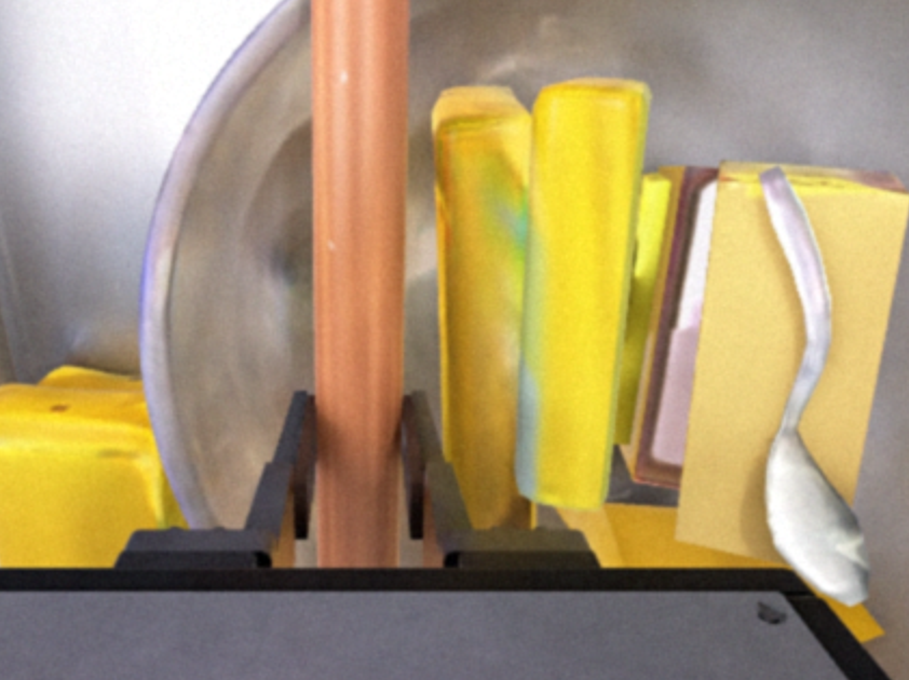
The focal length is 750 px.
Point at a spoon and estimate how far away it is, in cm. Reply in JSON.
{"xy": [812, 527], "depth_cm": 22.6}
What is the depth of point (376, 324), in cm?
19.3
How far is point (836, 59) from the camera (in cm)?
24.8
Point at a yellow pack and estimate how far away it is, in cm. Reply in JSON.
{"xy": [476, 117], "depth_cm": 21.7}
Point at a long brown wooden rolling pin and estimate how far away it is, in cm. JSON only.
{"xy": [359, 350], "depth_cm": 19.4}
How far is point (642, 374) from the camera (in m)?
0.29
